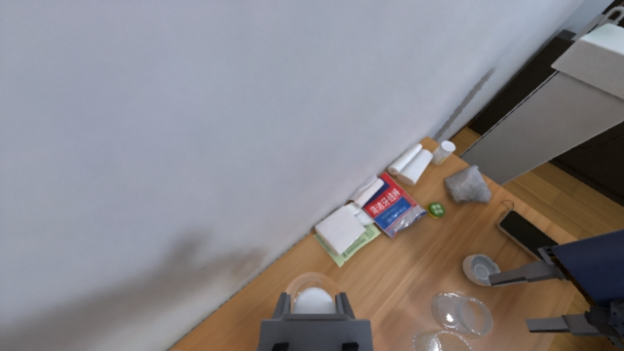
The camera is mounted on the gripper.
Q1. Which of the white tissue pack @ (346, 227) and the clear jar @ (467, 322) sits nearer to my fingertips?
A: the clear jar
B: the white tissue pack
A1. B: the white tissue pack

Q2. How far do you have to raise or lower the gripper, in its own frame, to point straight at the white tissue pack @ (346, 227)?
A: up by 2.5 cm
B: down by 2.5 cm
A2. B: down by 2.5 cm

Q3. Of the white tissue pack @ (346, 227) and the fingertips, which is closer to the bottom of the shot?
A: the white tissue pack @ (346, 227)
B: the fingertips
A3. B: the fingertips

